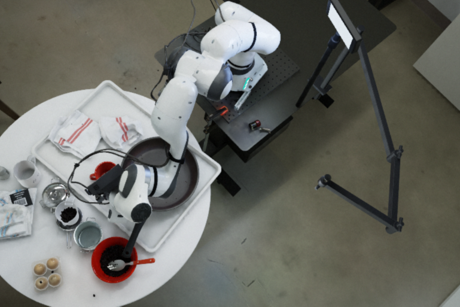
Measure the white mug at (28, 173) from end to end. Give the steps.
Actual size ≈ 11.5 cm
Opposite edges: (20, 161), (37, 185)
Size in the image = √((37 - 20)² + (185 - 161)²) = 29 px
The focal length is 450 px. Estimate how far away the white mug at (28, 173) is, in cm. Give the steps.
Distance from the camera = focal length × actual size / size in the image = 450 × 11.5 / 29 = 178.4 cm
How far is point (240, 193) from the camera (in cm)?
262.0
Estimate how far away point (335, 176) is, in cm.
272.3
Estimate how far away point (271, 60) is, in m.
2.016
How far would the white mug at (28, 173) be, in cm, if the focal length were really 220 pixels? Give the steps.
Distance from the camera = focal length × actual size / size in the image = 220 × 11.5 / 29 = 87.2 cm
